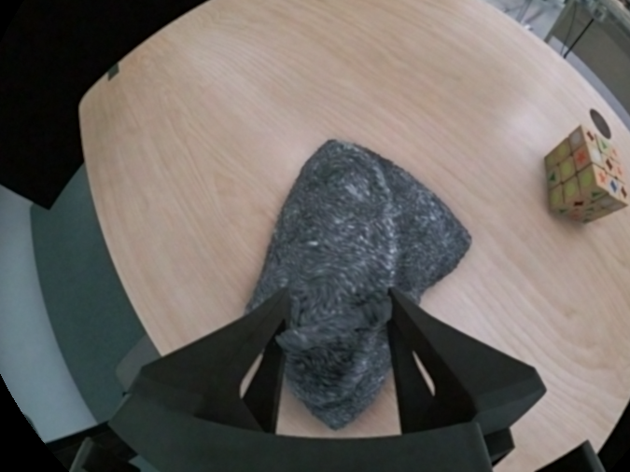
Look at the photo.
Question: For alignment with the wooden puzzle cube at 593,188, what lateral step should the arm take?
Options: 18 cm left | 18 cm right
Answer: 18 cm right

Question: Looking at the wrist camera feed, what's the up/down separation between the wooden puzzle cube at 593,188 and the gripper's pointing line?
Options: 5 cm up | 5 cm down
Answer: 5 cm up

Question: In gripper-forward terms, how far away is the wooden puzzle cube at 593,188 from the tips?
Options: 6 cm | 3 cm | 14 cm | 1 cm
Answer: 3 cm

